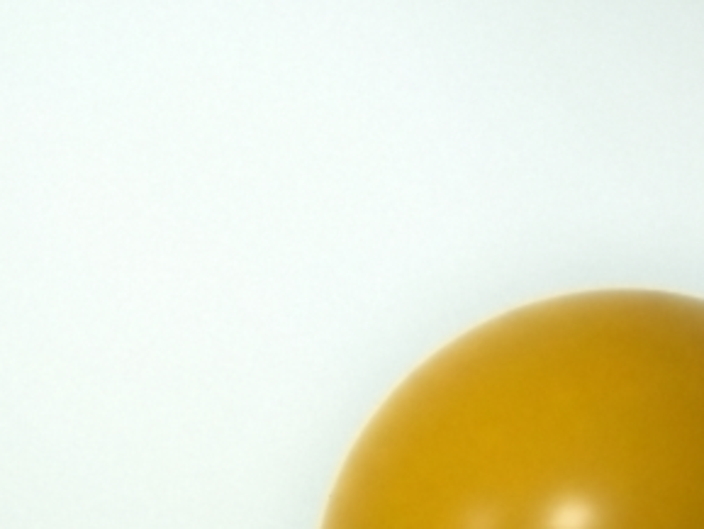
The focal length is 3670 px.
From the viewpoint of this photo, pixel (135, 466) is 41.9 cm away.
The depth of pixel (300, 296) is 41.8 cm.
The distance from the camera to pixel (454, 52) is 41.9 cm.
